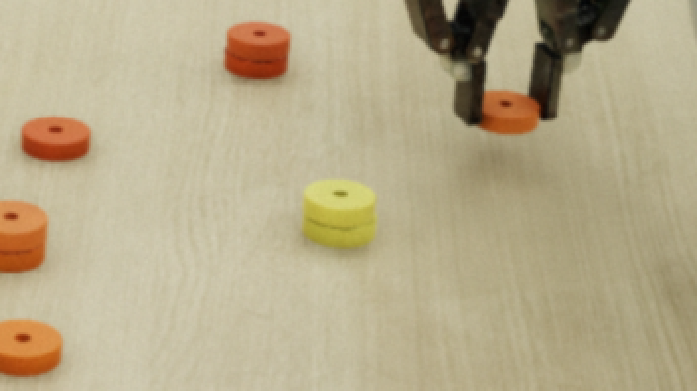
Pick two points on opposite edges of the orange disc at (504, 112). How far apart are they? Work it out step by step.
True size ~ 3.1 cm
Endpoints: (482, 112), (541, 112)
Size in the image = 541 - 482 = 59 px
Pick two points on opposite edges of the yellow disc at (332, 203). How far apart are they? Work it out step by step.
True size ~ 3.6 cm
Endpoints: (302, 203), (376, 203)
Size in the image = 376 - 302 = 74 px
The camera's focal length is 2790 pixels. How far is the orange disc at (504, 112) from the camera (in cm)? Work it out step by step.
Distance = focal length * true size / size in the image = 2790 * 3.1 / 59 = 146.6 cm
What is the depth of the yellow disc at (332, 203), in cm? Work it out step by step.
Distance = focal length * true size / size in the image = 2790 * 3.6 / 74 = 135.7 cm
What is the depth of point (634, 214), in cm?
140.7
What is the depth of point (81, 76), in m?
1.544
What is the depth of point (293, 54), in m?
1.587
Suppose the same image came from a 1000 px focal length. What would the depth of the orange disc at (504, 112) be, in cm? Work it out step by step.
Distance = focal length * true size / size in the image = 1000 * 3.1 / 59 = 52.5 cm
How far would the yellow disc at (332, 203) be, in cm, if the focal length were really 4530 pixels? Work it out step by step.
Distance = focal length * true size / size in the image = 4530 * 3.6 / 74 = 220.4 cm
